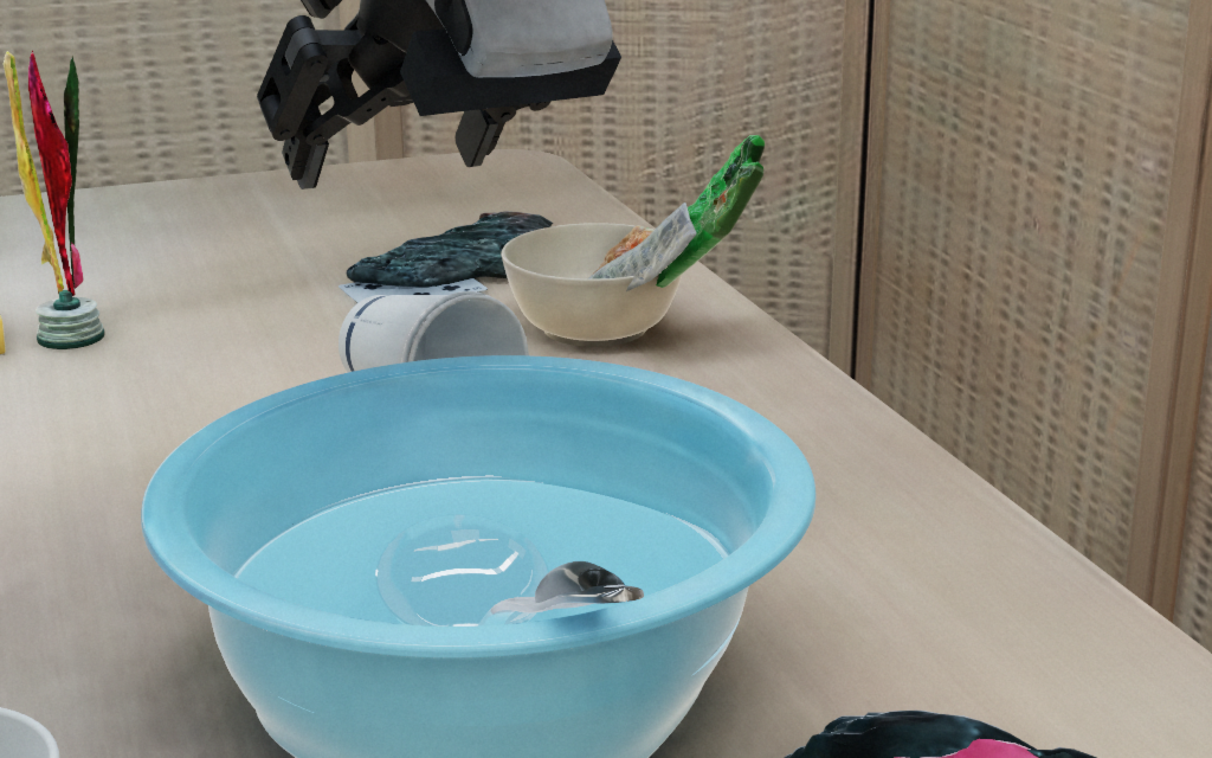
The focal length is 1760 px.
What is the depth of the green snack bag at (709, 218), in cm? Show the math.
Real span ≈ 10.3 cm
Edge pixels: (657, 286), (763, 150)
Apparent span = √((763 - 657)² + (286 - 150)²) = 172 px
Distance = focal length × real span / apparent span = 1760 × 10.3 / 172 = 105.4 cm
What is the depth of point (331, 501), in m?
0.778
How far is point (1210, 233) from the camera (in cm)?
121.6
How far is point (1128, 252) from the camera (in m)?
1.317
